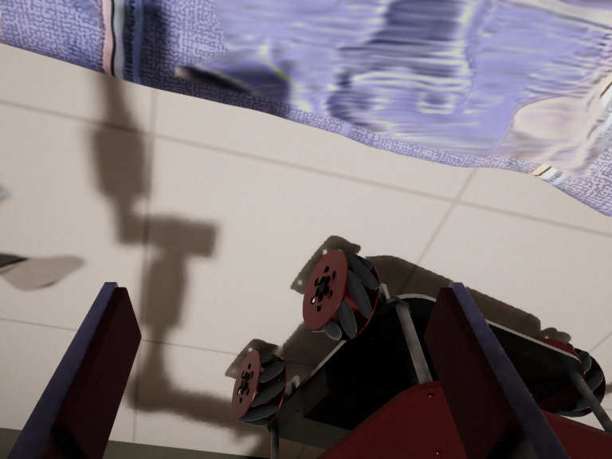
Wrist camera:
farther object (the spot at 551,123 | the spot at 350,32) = spot at 551,123
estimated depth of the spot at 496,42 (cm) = 24.8
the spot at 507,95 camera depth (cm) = 26.4
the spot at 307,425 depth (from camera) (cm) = 103.1
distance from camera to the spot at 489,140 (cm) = 28.1
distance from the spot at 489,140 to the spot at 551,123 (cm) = 4.2
